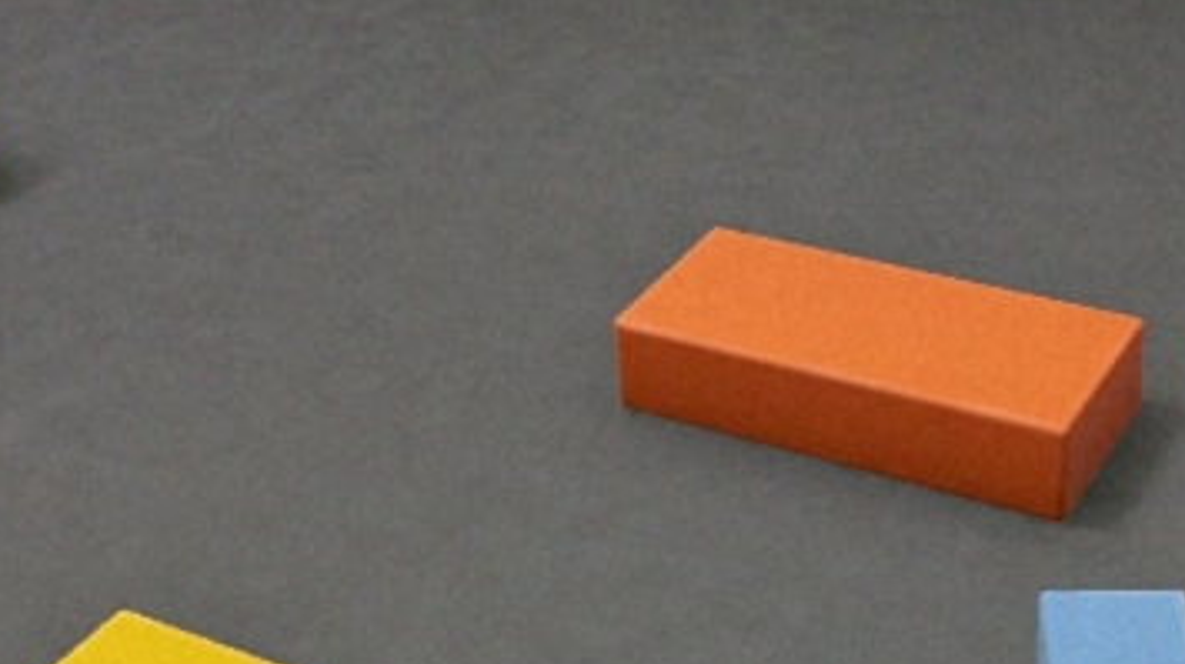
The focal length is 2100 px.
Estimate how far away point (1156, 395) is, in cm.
27.9
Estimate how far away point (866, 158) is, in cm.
34.3
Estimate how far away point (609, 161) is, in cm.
34.8
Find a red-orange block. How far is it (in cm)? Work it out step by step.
Pixel: (709, 321)
Endpoints: (621, 316), (1127, 426)
Apparent size = √((1127 − 621)² + (426 − 316)²) = 518 px
Actual size ≈ 6.7 cm
Distance = focal length × actual size ÷ apparent size = 2100 × 6.7 ÷ 518 = 27.2 cm
